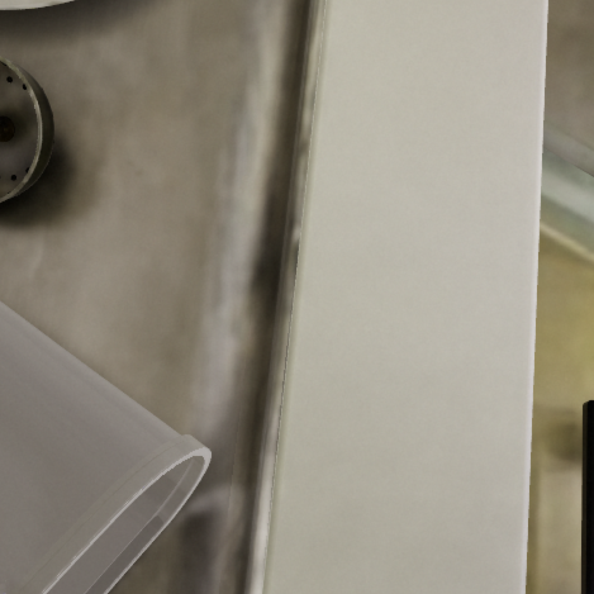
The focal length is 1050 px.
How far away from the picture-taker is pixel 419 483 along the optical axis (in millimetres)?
412

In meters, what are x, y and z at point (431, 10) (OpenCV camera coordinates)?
(0.060, -0.128, 0.459)

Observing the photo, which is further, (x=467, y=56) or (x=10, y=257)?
(x=10, y=257)

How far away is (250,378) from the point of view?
542 mm

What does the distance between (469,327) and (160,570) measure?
0.211 metres

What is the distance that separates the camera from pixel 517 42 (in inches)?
18.01

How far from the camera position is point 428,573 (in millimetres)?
405

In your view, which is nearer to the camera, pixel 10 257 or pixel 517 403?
pixel 517 403

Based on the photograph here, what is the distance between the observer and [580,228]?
1.333 metres

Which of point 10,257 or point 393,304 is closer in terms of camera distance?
point 393,304

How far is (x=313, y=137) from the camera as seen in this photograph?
444 mm

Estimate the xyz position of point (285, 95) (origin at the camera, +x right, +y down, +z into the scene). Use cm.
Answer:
(-0.6, -11.1, 57.7)

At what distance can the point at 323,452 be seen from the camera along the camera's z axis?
16.29 inches

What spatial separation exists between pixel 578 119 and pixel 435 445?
82.5 centimetres

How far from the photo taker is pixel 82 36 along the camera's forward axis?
602mm

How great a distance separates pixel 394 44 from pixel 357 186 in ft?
0.224

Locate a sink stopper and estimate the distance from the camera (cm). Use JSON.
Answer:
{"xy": [10, 124], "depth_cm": 56.8}

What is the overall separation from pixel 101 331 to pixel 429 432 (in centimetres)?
21.5
